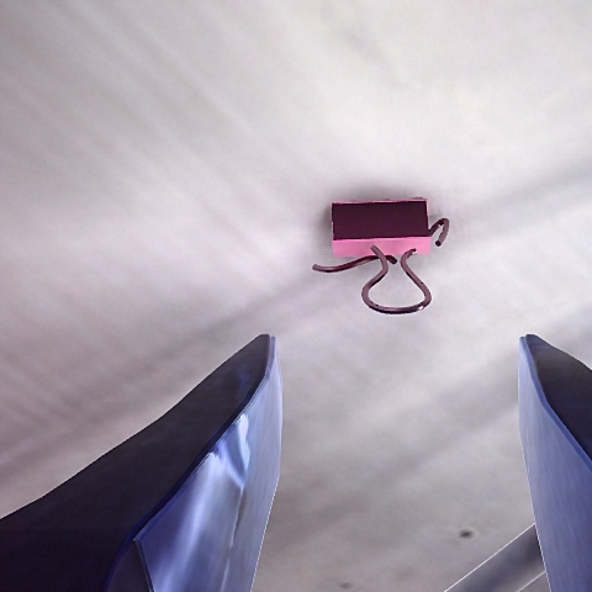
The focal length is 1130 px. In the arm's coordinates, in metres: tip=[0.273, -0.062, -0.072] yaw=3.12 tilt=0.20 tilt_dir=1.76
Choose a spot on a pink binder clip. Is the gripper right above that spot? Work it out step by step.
Pink binder clip: at (401, 221)
Spot straight below the gripper: (393, 259)
Gap right in the image ≈ 0.002 m
Gap up in the image ≈ 0.008 m
Image right, in the arm's axes = (cos(yaw), sin(yaw)) = (cos(3.12), sin(3.12)) = (-1.000, 0.022)
Image up, in the arm's axes = (-sin(yaw), cos(yaw)) = (-0.022, -1.000)
Move = gap right · image right + gap up · image up = 0.002 · (-1.000, 0.022) + 0.008 · (-0.022, -1.000) = (-0.002, -0.008) m
New position = tip + move = (0.273, -0.062) + (-0.002, -0.008) = (0.271, -0.070) m
Distance to move = √((-0.002)² + (-0.008)²) = 0.008 m
Lined up (within 0.02 m)? 0.008 < 0.02, so yes
